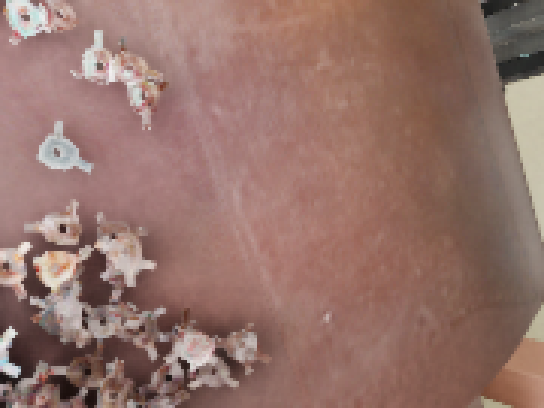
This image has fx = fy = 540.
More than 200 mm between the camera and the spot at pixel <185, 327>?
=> no
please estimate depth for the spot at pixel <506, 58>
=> 63.4 cm
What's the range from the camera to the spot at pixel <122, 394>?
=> 13.8 cm
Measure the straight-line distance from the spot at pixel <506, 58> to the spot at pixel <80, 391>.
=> 61.7 cm
